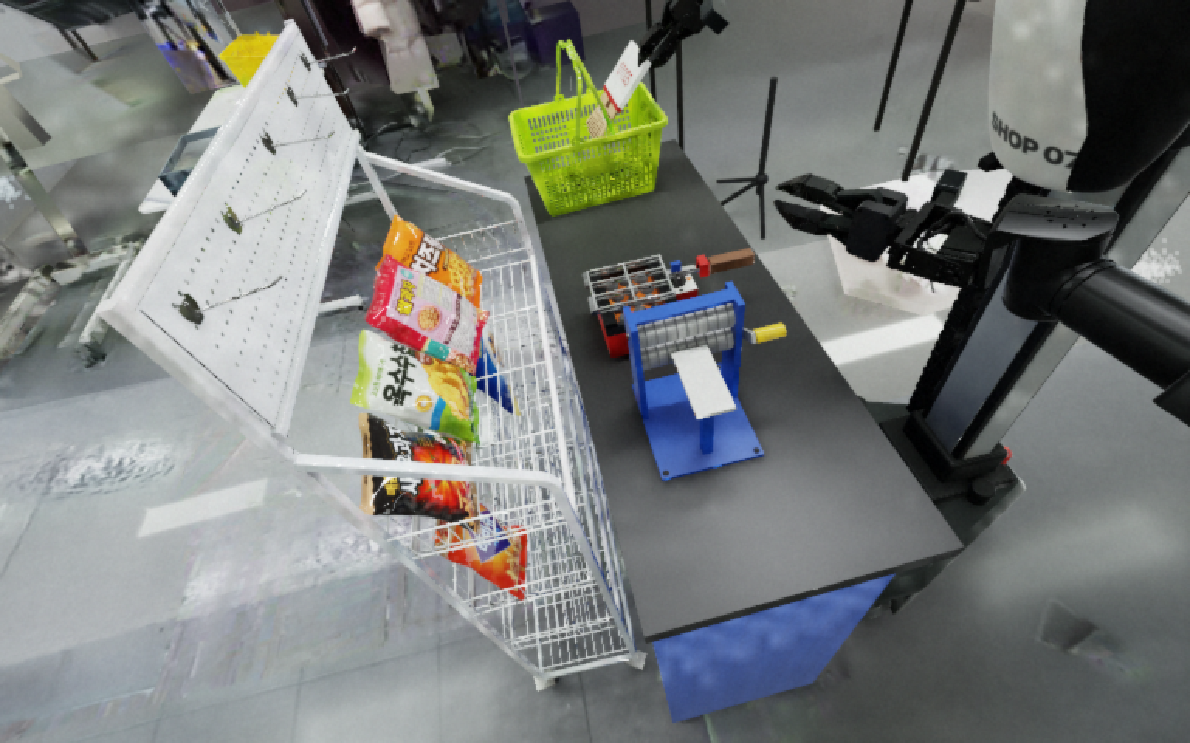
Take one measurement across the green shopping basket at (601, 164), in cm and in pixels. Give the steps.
Real span: about 37.0 cm
Opposite edges: (533, 106), (655, 188)
Span in pixels = sqrt((655 - 533)^2 + (188 - 106)^2) = 147 px
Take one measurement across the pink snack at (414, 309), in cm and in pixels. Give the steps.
Real span: about 22.1 cm
Opposite edges: (375, 288), (480, 345)
Span in pixels = sqrt((480 - 375)^2 + (345 - 288)^2) = 119 px
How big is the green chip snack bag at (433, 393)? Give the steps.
Real span: about 21.8 cm
Opposite edges: (359, 367), (478, 410)
Span in pixels = sqrt((478 - 359)^2 + (410 - 367)^2) = 127 px
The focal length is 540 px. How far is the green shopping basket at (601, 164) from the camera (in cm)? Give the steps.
Distance from the camera = focal length * real span / span in pixels = 540 * 37.0 / 147 = 135.9 cm
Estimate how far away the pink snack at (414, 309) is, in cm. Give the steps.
Distance from the camera = focal length * real span / span in pixels = 540 * 22.1 / 119 = 100.3 cm
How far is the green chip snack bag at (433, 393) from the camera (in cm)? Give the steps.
Distance from the camera = focal length * real span / span in pixels = 540 * 21.8 / 127 = 92.7 cm
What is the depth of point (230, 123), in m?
0.606
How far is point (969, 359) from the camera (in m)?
1.174
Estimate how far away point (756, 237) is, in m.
2.592
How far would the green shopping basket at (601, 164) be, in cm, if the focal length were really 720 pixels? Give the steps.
Distance from the camera = focal length * real span / span in pixels = 720 * 37.0 / 147 = 181.2 cm
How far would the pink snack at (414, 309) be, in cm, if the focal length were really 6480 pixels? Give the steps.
Distance from the camera = focal length * real span / span in pixels = 6480 * 22.1 / 119 = 1203.4 cm
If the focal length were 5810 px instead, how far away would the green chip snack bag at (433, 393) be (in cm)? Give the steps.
Distance from the camera = focal length * real span / span in pixels = 5810 * 21.8 / 127 = 997.3 cm
